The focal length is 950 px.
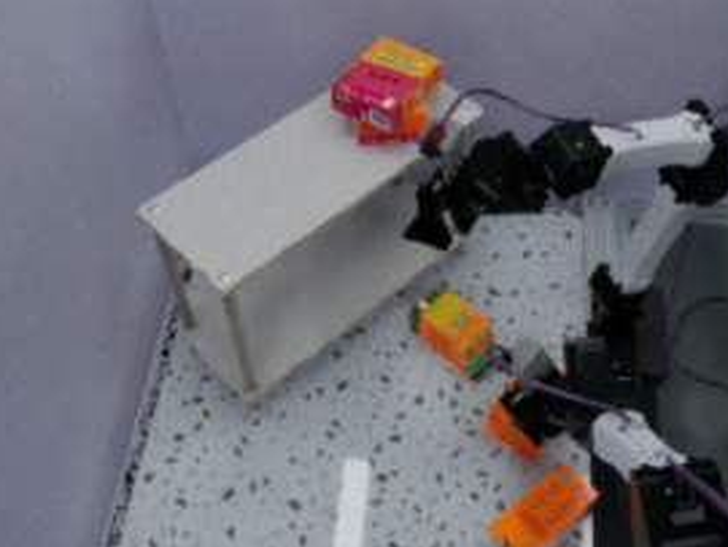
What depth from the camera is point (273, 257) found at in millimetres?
1292

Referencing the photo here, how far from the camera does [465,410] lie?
153.4 cm

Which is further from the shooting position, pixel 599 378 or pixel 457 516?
pixel 457 516

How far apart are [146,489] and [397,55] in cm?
76.1

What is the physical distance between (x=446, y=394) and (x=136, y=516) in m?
0.518

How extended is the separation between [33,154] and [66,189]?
106 millimetres

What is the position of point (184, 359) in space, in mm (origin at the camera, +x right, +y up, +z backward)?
(-299, -146, -1612)

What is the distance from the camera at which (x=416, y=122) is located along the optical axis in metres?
1.406

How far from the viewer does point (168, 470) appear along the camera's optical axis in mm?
1490

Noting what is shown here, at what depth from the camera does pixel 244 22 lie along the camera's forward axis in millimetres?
1563

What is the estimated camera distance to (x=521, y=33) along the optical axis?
1.515 meters

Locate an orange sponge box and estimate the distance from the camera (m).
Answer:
(562, 516), 1.348 m

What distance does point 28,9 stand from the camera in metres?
1.125

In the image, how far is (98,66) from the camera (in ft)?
4.412

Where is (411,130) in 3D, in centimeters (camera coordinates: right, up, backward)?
(7.2, 21.2, -141.9)

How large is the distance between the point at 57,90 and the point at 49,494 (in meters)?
0.524
